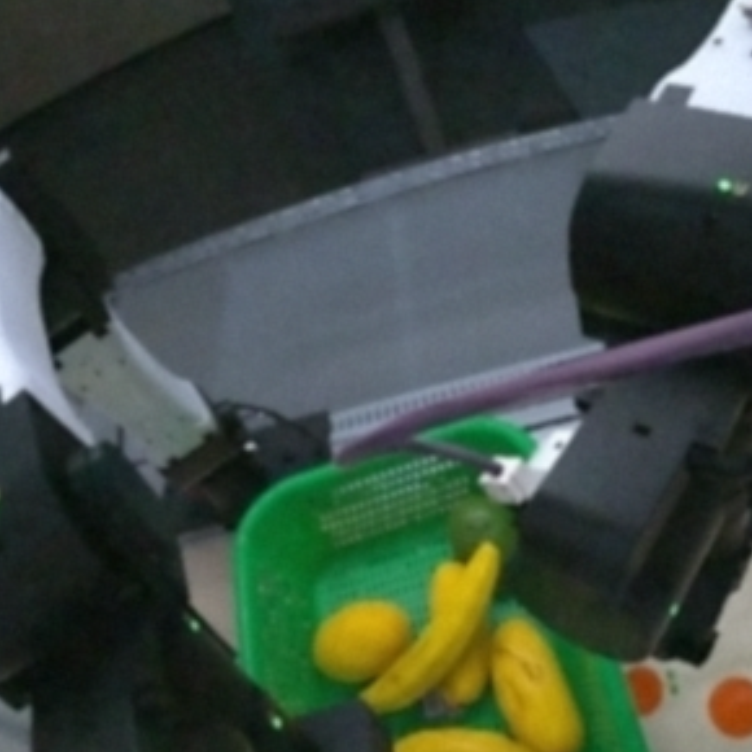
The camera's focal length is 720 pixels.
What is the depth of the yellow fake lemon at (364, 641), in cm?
58.7
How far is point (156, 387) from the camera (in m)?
0.503
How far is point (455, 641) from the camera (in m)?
0.511
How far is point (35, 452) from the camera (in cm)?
18.7
